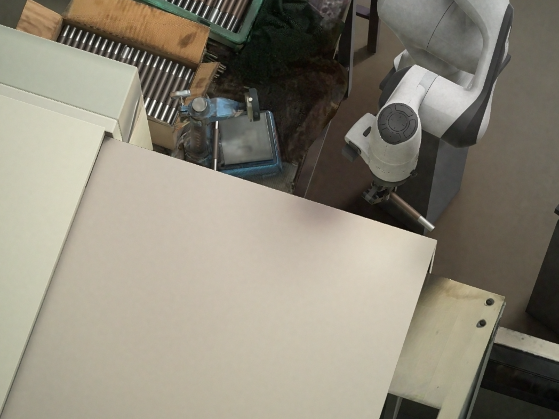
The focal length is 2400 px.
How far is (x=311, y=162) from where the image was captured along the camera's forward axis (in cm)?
518.1

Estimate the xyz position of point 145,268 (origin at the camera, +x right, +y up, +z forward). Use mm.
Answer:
(-218, -97, 3905)

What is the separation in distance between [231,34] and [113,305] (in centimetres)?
89.7

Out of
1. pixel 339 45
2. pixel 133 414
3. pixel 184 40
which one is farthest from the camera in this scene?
pixel 339 45

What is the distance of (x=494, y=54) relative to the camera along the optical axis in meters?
4.072

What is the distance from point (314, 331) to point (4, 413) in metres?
0.514

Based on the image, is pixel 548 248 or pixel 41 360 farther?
pixel 548 248

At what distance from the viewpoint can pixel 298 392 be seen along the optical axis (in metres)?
3.843

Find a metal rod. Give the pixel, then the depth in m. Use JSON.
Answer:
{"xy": [405, 206], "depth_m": 4.350}

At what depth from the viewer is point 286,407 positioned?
3836 millimetres

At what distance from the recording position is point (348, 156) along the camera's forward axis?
4.219 metres

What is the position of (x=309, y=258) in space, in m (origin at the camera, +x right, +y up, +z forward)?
(0.049, -0.079, 3.907)

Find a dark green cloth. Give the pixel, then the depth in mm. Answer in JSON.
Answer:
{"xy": [271, 47], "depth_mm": 4710}

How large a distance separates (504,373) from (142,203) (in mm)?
857

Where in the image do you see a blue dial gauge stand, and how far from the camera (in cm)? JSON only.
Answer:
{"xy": [252, 138], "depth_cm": 463.8}

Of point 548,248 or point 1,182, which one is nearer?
point 1,182

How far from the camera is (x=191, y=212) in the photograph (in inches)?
154.78

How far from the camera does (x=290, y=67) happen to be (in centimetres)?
471.8

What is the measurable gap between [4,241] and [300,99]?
3.190 ft

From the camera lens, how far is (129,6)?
15.117 feet
